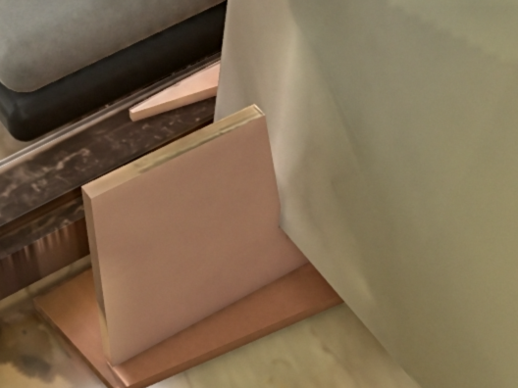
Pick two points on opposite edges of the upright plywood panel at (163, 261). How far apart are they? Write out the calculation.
Physical size: about 31.2 cm
Endpoints: (41, 314), (280, 211)
Apparent size = sqrt((280 - 41)^2 + (314 - 211)^2) = 260 px
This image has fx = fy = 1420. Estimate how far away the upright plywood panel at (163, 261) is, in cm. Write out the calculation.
Distance from the camera = focal length * physical size / apparent size = 1420 * 31.2 / 260 = 170.4 cm
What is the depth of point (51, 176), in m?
1.72
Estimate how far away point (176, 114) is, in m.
1.76
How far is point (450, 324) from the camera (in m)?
1.36
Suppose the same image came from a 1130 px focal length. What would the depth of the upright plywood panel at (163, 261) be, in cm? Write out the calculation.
Distance from the camera = focal length * physical size / apparent size = 1130 * 31.2 / 260 = 135.6 cm
